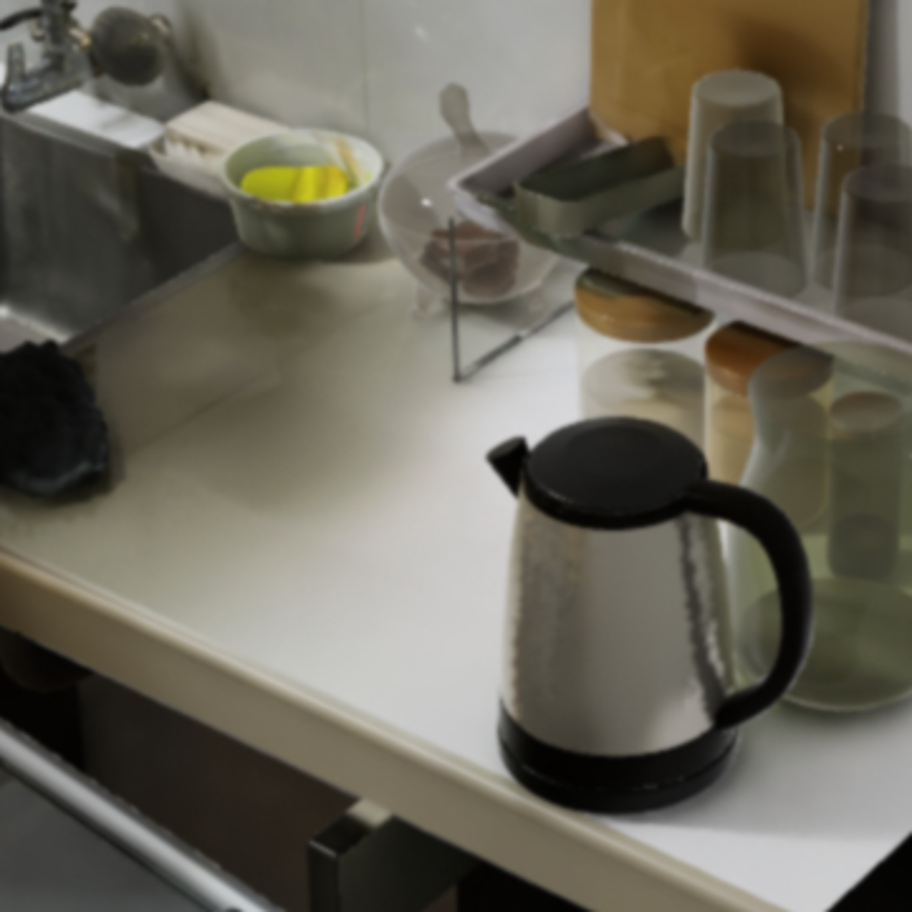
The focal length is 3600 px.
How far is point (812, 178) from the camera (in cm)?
257.6
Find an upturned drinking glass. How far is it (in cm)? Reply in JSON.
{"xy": [893, 218], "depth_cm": 237.1}
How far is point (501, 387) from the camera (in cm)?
265.3
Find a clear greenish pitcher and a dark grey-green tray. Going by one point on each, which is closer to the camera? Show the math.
Clear greenish pitcher: pixel (845, 468), depth ≈ 220.5 cm
Dark grey-green tray: pixel (620, 173), depth ≈ 260.6 cm
Comparison: 220.5 < 260.6
Closer: clear greenish pitcher
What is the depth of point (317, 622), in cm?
238.7
